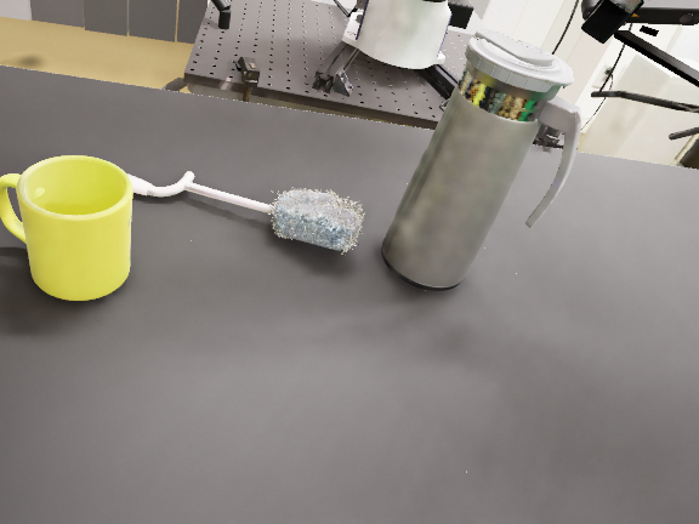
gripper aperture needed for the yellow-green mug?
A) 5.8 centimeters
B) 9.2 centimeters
B) 9.2 centimeters
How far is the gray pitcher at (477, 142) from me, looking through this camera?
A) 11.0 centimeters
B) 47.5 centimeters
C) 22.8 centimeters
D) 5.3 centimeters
B) 47.5 centimeters
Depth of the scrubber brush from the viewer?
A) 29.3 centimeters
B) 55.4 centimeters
B) 55.4 centimeters
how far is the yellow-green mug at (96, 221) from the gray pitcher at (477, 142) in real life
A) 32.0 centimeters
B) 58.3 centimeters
A) 32.0 centimeters
